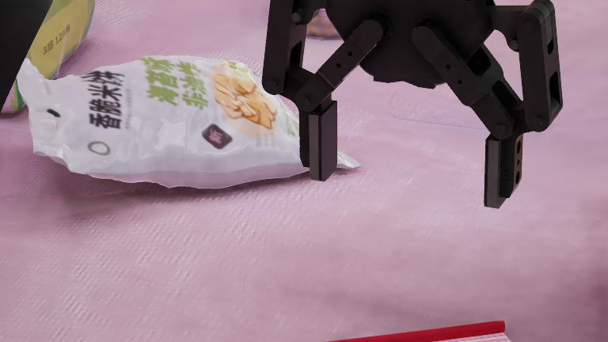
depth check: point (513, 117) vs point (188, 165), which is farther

point (188, 165)

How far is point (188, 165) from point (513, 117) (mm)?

238

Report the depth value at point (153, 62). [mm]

1161

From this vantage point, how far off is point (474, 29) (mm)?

938

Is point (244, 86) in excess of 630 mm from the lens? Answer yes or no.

yes

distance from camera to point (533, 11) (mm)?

925

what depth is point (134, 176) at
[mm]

1105

